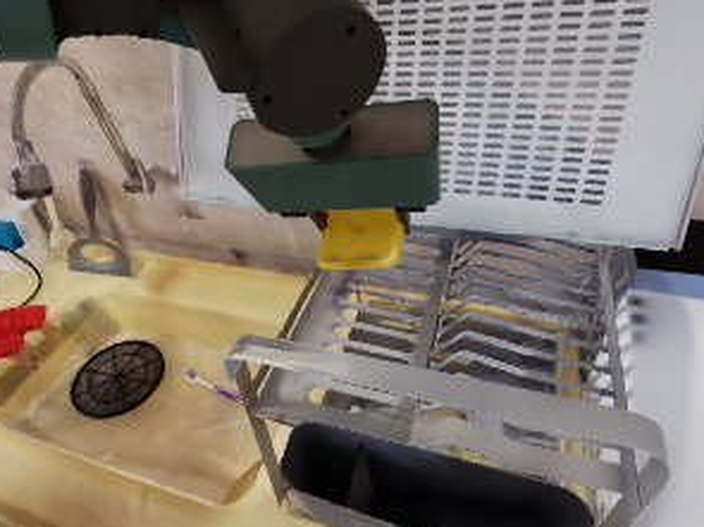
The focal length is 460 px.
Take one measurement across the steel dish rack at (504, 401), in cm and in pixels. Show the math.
Physical size ~ 33.5 cm
Opposite edges: (224, 361), (627, 404)
Size in pixels = sqrt((627 - 224)**2 + (404 - 361)**2) = 405 px
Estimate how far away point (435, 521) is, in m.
0.377
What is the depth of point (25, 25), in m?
0.139
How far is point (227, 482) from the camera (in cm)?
63.7
